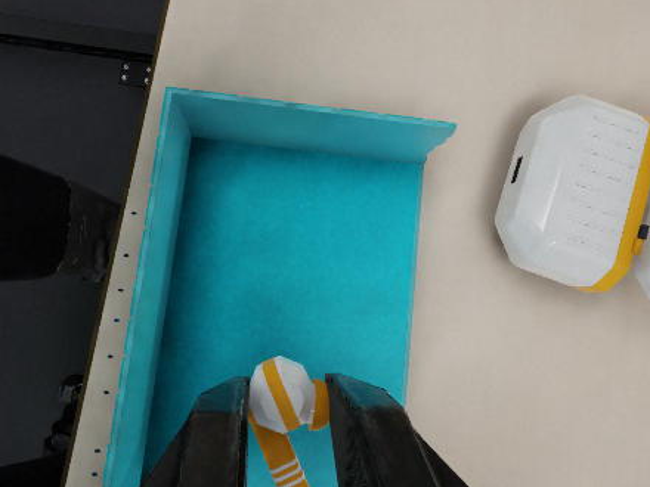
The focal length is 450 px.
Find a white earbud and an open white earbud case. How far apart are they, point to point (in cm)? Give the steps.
White earbud: pixel (284, 406), depth ~ 8.9 cm
Open white earbud case: pixel (545, 222), depth ~ 12.1 cm
Difference in the image plane ~ 8.1 cm
Depth difference = 12.1 - 8.9 = 3.2 cm
Total distance = sqrt(difference in the image plane**2 + depth difference**2) = sqrt(8.1**2 + 3.2**2) = 8.7 cm
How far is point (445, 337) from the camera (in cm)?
13.8
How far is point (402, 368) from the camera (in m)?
0.13
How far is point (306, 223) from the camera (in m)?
0.14
